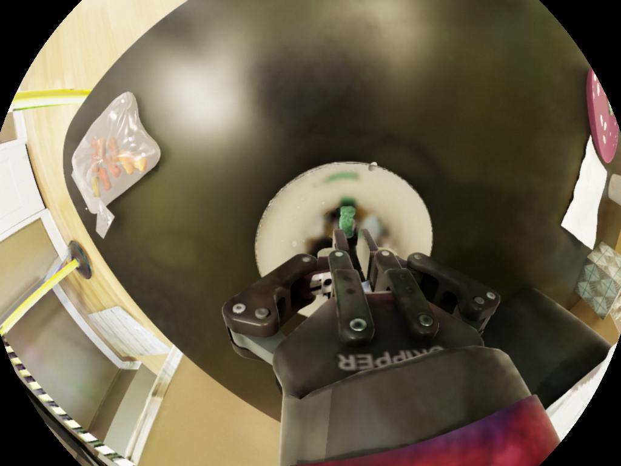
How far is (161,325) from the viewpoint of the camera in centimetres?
26.9

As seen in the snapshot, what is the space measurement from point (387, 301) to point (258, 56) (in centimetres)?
19.4

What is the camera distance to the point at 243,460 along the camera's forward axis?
0.387m

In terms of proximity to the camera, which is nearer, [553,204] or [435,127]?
[435,127]

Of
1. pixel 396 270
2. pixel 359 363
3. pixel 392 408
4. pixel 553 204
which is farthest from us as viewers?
pixel 553 204

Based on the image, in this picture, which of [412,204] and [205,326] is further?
[205,326]

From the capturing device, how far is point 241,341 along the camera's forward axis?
82 millimetres

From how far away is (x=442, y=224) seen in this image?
19.9 cm

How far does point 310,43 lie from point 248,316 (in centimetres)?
19.1

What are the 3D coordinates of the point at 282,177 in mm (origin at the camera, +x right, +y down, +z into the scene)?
(-23, -46, 182)

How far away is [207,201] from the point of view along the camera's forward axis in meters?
0.191

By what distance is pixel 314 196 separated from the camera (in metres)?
0.178

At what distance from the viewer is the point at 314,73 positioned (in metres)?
0.146

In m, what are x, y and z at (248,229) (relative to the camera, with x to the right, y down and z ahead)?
(-0.057, -0.004, 0.202)

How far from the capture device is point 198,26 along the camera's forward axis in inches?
4.74

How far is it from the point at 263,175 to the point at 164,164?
10.1 centimetres

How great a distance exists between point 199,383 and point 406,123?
1.066 meters
